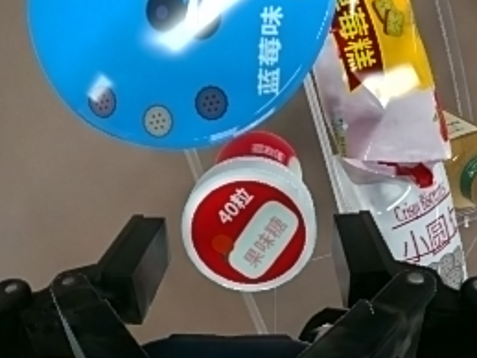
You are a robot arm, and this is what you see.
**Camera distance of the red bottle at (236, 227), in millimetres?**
About 160 mm from the camera.

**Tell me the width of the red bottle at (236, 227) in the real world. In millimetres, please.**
I'd estimate 53 mm.

